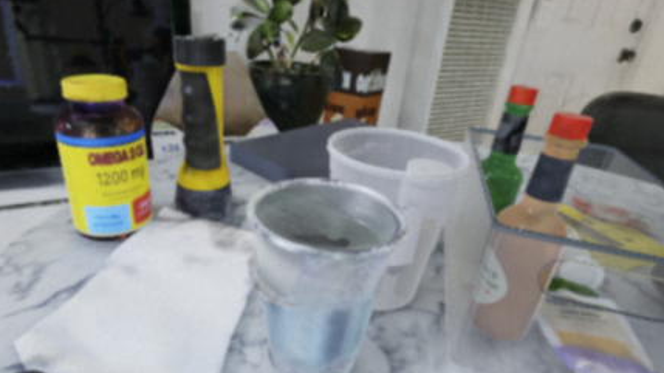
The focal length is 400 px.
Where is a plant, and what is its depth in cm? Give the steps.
Pixel: (280, 85)
Edges: (246, 49), (357, 17)
Span in pixels = sqrt((357 - 246)^2 + (49 - 17)^2) = 116 px
Actual span ≈ 25.0 cm
Distance = focal length * actual span / span in pixels = 400 * 25.0 / 116 = 86.2 cm
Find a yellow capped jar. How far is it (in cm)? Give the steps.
Pixel: (96, 140)
Edges: (96, 102), (110, 241)
Span in pixels = sqrt((110 - 96)^2 + (241 - 102)^2) = 140 px
Actual span ≈ 14.0 cm
Distance = focal length * actual span / span in pixels = 400 * 14.0 / 140 = 40.0 cm
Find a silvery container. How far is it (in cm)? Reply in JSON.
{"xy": [332, 284], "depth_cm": 22.6}
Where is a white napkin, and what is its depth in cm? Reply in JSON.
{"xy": [180, 277], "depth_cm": 37.6}
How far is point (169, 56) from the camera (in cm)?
86.1
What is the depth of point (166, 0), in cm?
82.2
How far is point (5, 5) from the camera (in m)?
0.71
